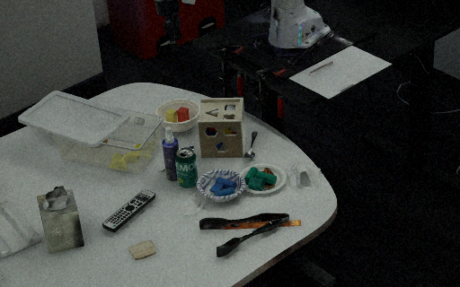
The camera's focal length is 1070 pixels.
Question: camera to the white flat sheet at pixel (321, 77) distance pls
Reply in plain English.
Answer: It's roughly 3.54 m from the lens.

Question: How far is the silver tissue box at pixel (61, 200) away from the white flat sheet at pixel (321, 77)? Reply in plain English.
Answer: The distance is about 0.97 m.

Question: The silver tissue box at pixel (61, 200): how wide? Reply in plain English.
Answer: It's about 0.11 m across.

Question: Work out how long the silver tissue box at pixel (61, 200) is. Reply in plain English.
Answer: I make the silver tissue box at pixel (61, 200) about 0.18 m.

